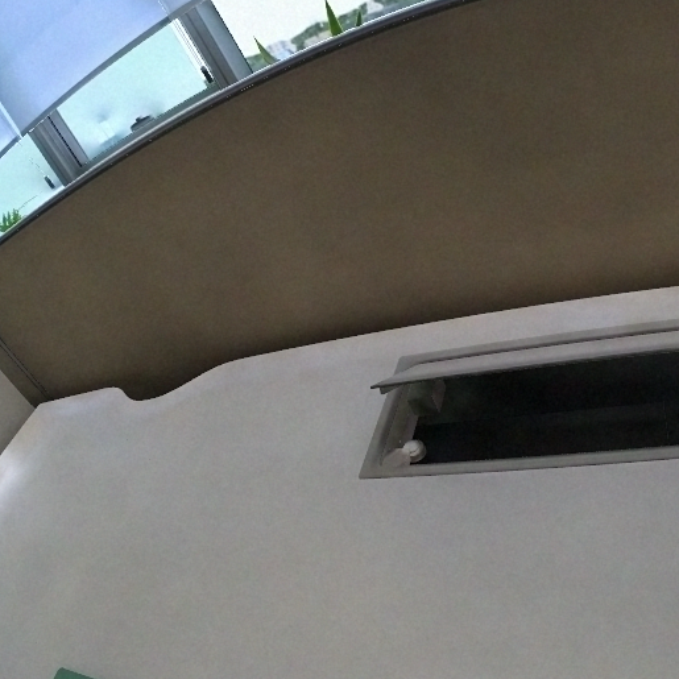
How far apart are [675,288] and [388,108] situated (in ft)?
0.919

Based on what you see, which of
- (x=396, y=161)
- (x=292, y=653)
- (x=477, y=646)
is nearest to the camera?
(x=477, y=646)

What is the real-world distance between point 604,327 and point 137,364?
0.612 meters

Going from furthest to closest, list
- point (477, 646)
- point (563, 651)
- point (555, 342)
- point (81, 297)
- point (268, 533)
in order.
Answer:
point (81, 297)
point (555, 342)
point (268, 533)
point (477, 646)
point (563, 651)

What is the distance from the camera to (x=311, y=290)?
59.3 cm

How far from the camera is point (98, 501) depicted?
0.536 m

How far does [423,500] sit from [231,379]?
0.315m

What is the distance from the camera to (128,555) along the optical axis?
0.442 m

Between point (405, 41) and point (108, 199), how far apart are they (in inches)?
14.35

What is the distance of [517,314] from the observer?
1.574 ft

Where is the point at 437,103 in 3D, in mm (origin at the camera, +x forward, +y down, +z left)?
(427, -193, -78)

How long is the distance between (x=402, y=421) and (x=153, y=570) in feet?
0.789

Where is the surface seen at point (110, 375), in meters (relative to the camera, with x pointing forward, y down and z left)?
(0.806, 0.046, 0.348)

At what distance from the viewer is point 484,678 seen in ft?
0.789

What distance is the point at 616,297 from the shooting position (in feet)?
1.444

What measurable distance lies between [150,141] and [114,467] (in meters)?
0.350

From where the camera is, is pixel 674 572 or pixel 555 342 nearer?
pixel 674 572

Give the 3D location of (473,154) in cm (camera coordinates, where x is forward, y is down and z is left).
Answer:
(44.6, -15.7, -11.1)

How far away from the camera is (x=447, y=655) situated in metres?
0.260

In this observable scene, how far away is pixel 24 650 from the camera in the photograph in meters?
0.395

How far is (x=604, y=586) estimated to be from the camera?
25.3 cm

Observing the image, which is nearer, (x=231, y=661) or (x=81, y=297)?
(x=231, y=661)
